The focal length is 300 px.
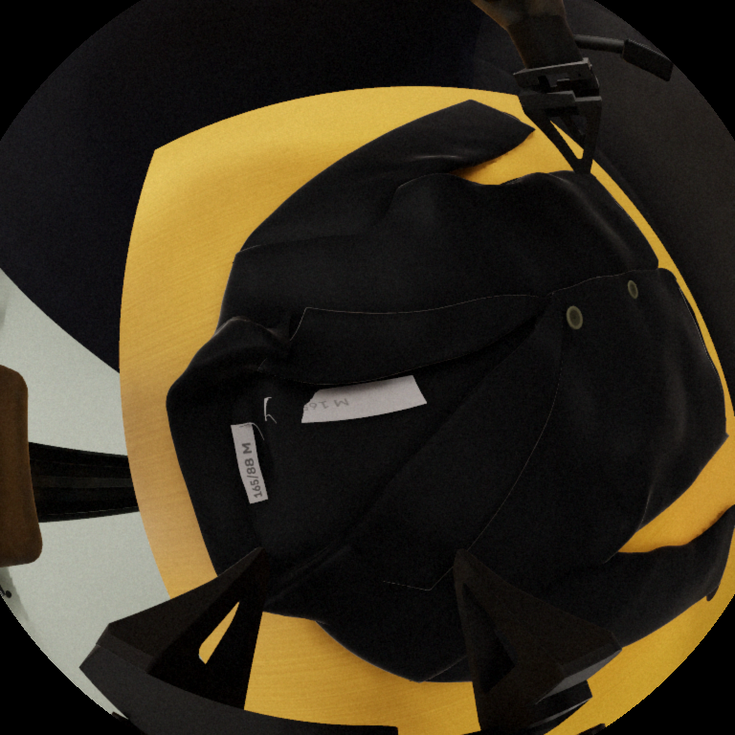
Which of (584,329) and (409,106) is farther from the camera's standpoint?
(409,106)

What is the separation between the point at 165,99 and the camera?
374 mm

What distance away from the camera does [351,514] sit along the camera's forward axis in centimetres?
19.1

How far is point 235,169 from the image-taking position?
30.6 cm

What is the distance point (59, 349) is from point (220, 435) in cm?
178.9

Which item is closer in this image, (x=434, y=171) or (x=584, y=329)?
(x=584, y=329)

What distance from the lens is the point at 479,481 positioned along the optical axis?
0.184 m

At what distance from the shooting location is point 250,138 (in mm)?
332

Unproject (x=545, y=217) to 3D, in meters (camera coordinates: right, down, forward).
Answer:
(0.192, -0.162, 0.254)

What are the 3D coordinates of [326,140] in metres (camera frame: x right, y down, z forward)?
(-0.056, -0.312, 0.323)

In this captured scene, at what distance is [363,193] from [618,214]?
0.385 m

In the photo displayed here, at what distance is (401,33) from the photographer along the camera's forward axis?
0.456 meters

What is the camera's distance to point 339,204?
254mm

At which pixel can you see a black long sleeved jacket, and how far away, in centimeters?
[364,357], 20.1 centimeters

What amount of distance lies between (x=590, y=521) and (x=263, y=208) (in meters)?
0.431

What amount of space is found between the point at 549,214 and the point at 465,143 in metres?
0.163

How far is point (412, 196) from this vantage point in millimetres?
247
